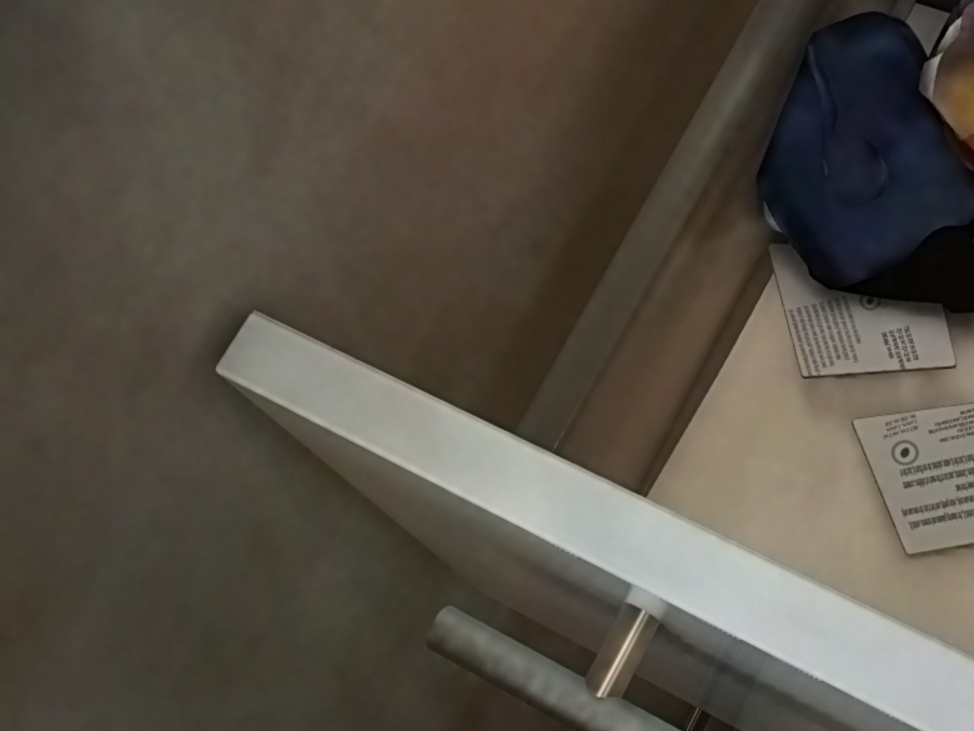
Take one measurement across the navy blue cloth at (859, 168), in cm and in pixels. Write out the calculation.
Real span ≈ 8.7 cm
Endpoints: (808, 41), (898, 264)
Span in the image = √((898 − 808)² + (264 − 41)²) = 240 px
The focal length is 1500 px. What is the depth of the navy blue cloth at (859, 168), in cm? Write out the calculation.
Distance from the camera = focal length × real span ÷ span in the image = 1500 × 8.7 ÷ 240 = 54.4 cm
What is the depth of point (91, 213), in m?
0.33
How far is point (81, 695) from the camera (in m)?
0.39
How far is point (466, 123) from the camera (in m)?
0.46
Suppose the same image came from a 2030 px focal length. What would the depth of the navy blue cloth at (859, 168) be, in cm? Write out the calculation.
Distance from the camera = focal length × real span ÷ span in the image = 2030 × 8.7 ÷ 240 = 73.6 cm
